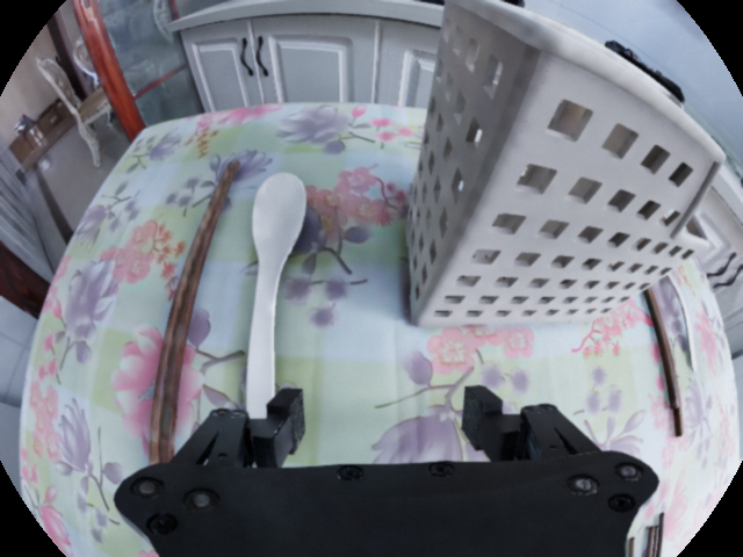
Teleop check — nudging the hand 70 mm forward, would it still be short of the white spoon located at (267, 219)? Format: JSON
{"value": true}
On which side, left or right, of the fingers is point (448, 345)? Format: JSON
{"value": "right"}
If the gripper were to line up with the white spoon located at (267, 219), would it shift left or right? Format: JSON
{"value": "left"}
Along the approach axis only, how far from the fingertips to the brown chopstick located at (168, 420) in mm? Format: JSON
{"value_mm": 28}
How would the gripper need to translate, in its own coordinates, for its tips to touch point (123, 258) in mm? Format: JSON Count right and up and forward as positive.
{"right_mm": -214, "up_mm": 70, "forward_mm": 80}
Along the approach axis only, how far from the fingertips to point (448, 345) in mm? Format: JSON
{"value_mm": 66}
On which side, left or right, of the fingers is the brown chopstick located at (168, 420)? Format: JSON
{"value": "left"}
